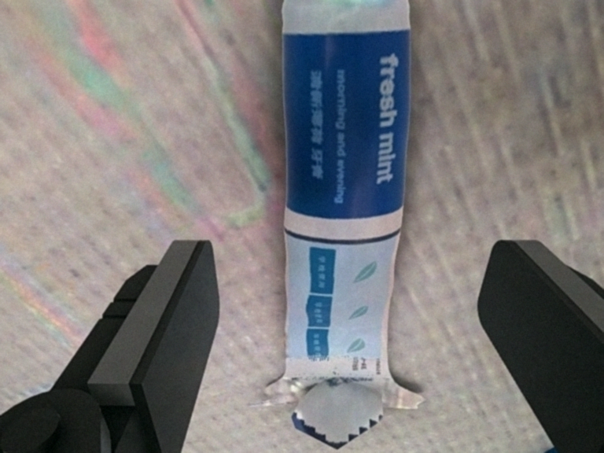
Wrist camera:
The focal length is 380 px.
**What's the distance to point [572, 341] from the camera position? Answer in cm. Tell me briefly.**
About 5.7 cm.

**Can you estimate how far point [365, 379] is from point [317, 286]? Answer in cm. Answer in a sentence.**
They're about 6.8 cm apart.

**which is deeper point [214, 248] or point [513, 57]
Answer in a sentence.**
That would be point [214, 248].

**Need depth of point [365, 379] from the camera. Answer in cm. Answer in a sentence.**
It's roughly 18.1 cm from the lens.

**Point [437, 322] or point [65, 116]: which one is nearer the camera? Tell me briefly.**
Should be point [65, 116].

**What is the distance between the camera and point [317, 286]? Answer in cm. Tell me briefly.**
Estimated at 14.3 cm.

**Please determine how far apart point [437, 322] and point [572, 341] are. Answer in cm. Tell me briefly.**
Estimated: 11.8 cm.

